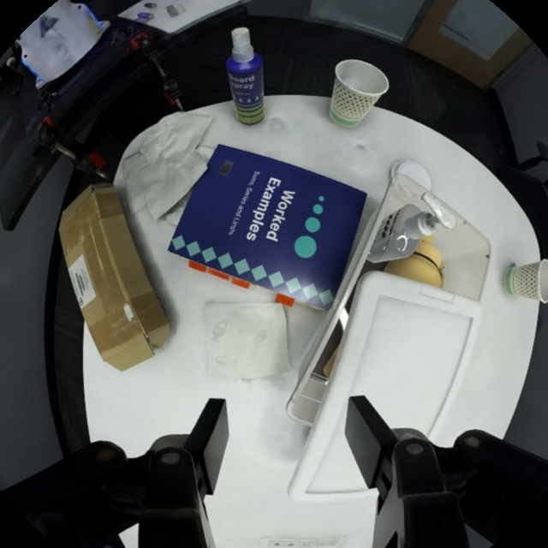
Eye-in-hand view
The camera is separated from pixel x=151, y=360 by 35.5 cm.
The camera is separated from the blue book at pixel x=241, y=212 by 32.1 cm.
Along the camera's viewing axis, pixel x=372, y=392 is 23.6 cm out.
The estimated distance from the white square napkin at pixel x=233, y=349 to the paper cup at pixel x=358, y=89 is 49.9 cm.
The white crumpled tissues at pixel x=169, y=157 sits 35.3 cm from the camera.
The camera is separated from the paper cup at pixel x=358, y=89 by 32.4 cm.
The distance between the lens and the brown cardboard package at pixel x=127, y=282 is 30.0 cm.
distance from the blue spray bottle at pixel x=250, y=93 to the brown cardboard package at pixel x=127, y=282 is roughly 33.1 cm
